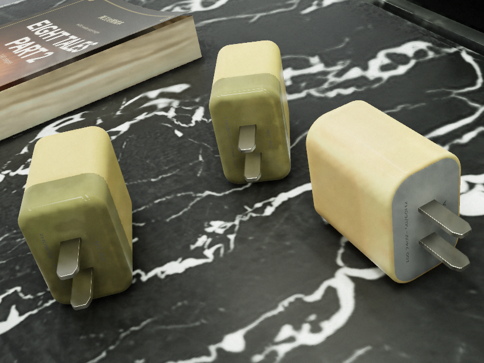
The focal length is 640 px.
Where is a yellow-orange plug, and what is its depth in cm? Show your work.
Pixel: (371, 182)
Opposite edges: (373, 106), (404, 283)
Size in the image = √((404 − 373)² + (283 − 106)²) = 180 px
Physical size ≈ 5.6 cm
Depth = focal length × physical size ÷ size in the image = 640 × 5.6 ÷ 180 = 19.9 cm
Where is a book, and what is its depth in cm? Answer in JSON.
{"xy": [17, 93], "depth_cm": 30.3}
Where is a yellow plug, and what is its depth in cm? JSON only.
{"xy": [259, 113], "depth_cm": 23.3}
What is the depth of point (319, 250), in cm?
21.6
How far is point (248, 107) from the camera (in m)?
0.23
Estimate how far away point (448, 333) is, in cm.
18.0
